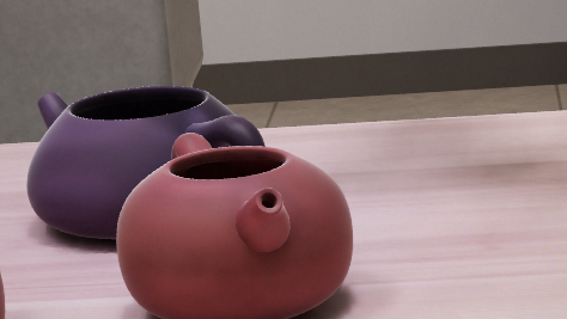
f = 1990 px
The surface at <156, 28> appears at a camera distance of 1136 millimeters.
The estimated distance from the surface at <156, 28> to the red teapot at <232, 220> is 496 millimeters.
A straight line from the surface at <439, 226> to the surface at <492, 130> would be 146 millimeters long.
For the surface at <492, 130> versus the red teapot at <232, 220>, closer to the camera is the red teapot at <232, 220>.
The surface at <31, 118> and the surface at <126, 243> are 494 millimeters apart.
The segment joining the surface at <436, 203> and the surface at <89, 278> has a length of 148 millimeters.
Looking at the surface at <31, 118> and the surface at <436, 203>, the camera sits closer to the surface at <436, 203>.
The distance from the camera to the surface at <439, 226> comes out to 770 millimeters.
